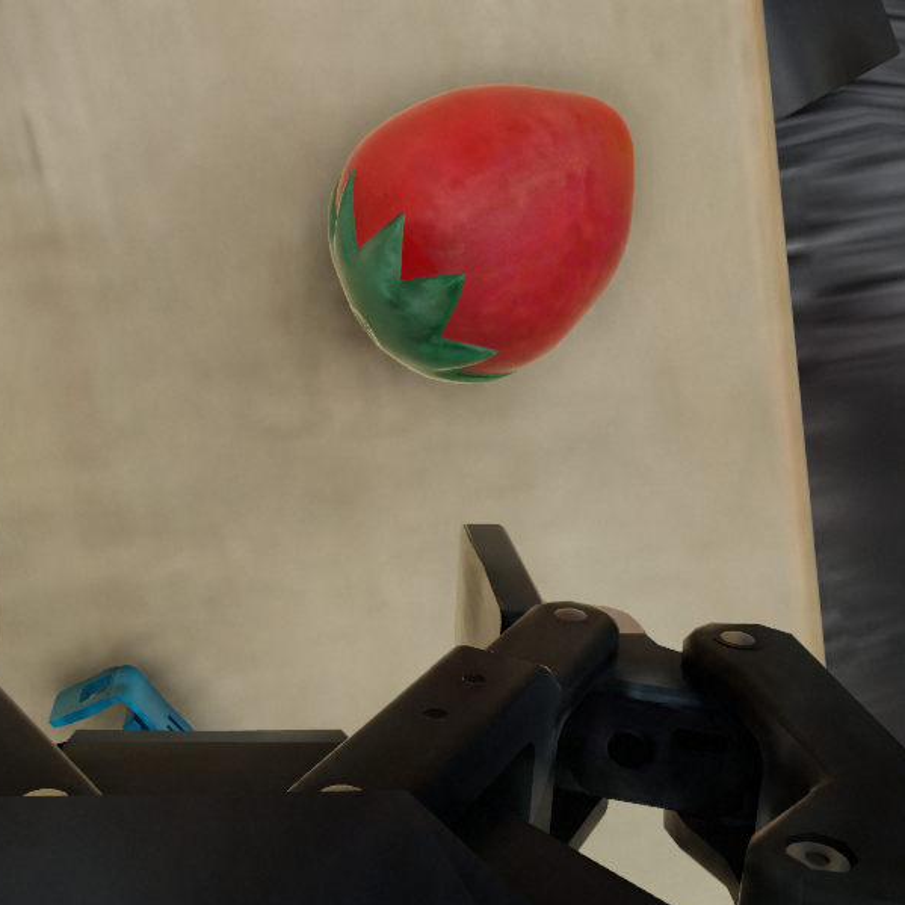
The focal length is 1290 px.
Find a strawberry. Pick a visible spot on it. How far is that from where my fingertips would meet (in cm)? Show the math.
Where the fingertips would meet: pixel (230, 562), depth ≈ 21.0 cm
Strawberry: pixel (472, 298), depth ≈ 18.4 cm
Ahead = object depth − fingertip depth = 18.4 − 21.0 = -2.6 cm
Right of the fingertips ≈ 3.5 cm
Down from the fingertips ≈ -3.9 cm
Distance = √(ahead² + right² + down²) = √((-2.6)² + 3.5² + (-3.9)²) = 5.8 cm
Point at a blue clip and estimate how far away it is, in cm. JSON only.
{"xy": [145, 712], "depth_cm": 23.4}
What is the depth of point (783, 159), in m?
1.148
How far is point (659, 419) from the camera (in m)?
0.233
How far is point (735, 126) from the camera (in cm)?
21.9
